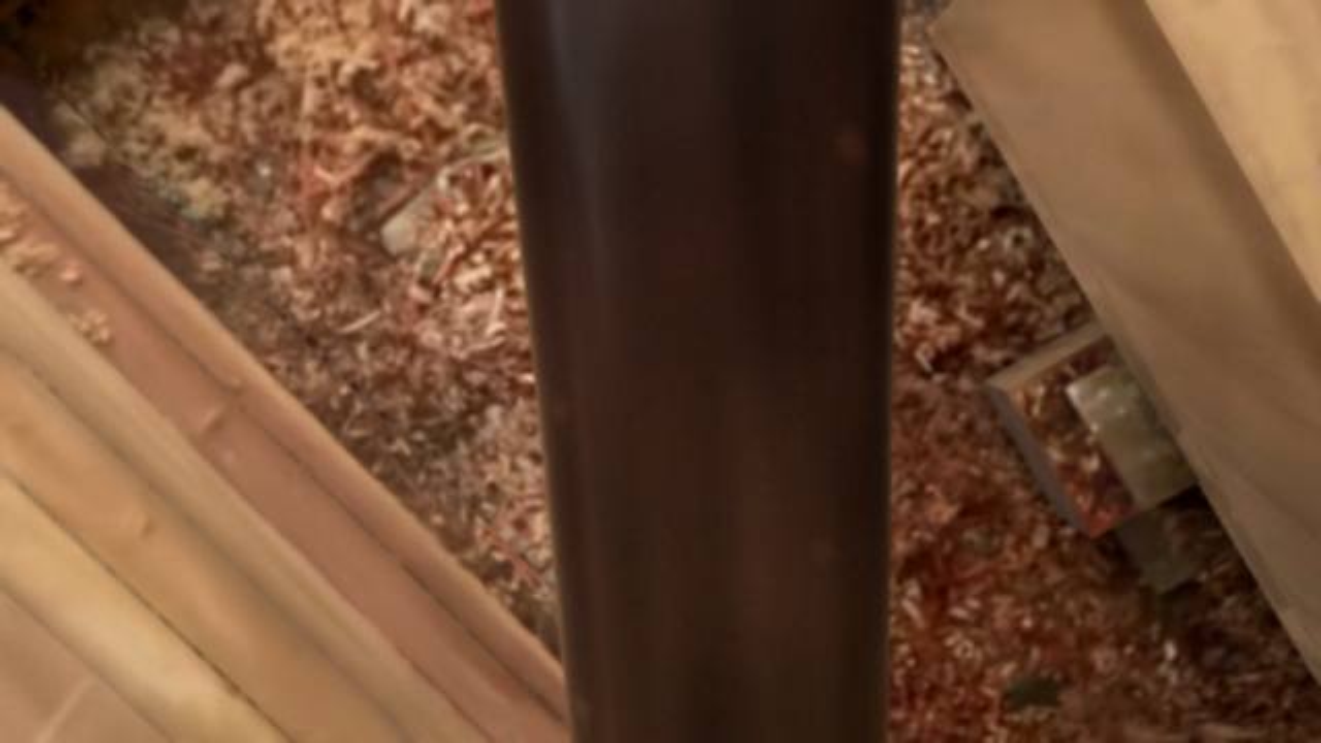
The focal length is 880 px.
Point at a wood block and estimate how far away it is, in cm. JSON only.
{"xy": [1070, 382], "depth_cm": 37.7}
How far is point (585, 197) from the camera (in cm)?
6.0
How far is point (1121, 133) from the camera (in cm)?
26.4
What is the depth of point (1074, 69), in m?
0.27
